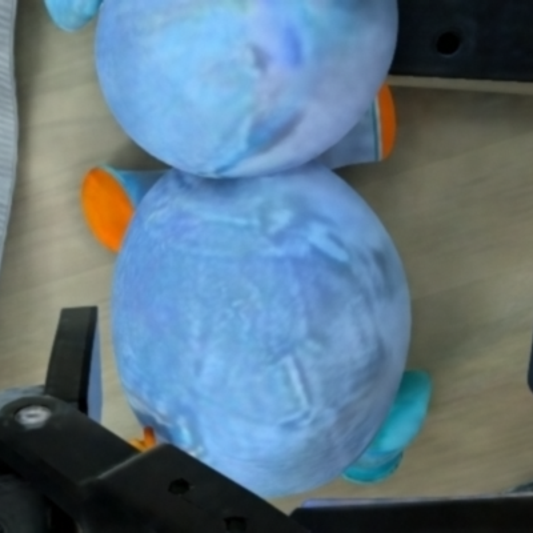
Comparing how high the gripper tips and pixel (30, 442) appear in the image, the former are higher.
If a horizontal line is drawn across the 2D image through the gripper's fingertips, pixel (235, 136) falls above it.
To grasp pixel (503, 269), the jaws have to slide right.
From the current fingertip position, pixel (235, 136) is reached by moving 0.006 m to the left, 0.019 m up and 0.080 m forward.
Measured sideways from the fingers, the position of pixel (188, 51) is 0.020 m to the left.
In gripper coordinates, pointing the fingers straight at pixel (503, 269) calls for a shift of 0.135 m to the right and 0.072 m down.
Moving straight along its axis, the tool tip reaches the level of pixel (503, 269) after 0.196 m.
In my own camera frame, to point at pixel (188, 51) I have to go up.
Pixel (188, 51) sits 0.226 m from the camera.
